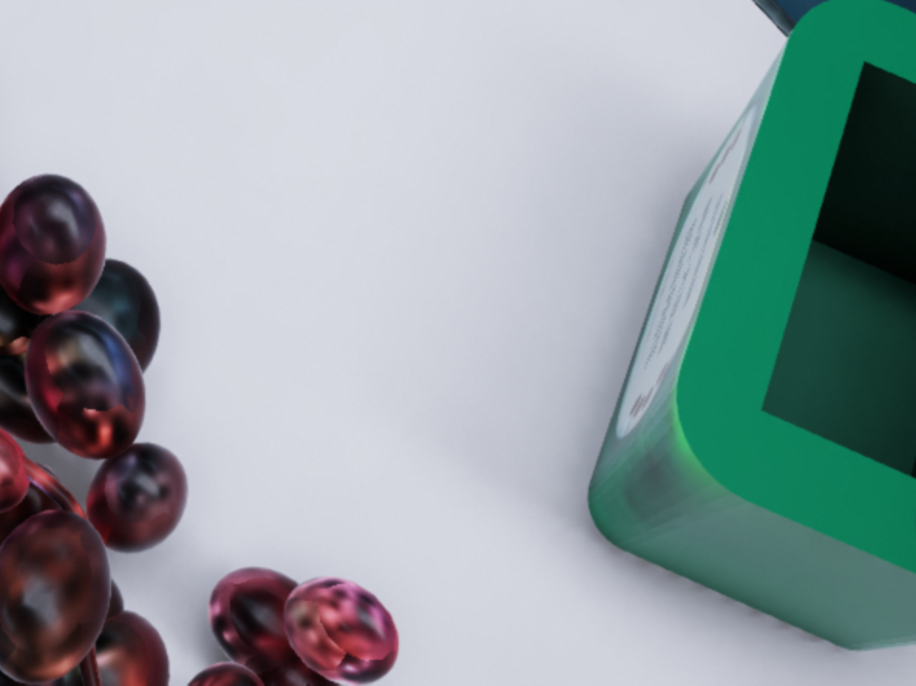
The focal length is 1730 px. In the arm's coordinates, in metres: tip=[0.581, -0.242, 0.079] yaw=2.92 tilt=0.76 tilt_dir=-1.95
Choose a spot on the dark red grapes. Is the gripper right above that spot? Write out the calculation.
Dark red grapes: at (65, 370)
Where the gripper would land: below the picture
Gap right in the picture ≈ -0.019 m
Gap up in the picture ≈ 0.039 m
Picture right, in the arm's axes = (cos(yaw), sin(yaw)) = (cos(2.92), sin(2.92)) = (-0.976, 0.220)
Picture up, in the arm's axes = (-sin(yaw), cos(yaw)) = (-0.220, -0.976)
Move = gap right * picture right + gap up * picture up = -0.019 * (-0.976, 0.220) + 0.039 * (-0.220, -0.976) = (0.010, -0.042) m
New position = tip + move = (0.581, -0.242) + (0.010, -0.042) = (0.591, -0.284) m
Length of the move = sqrt(0.010^2 + (-0.042)^2) = 0.043 m
Lined up (within 0.02 m)? 0.043 >= 0.02, so no
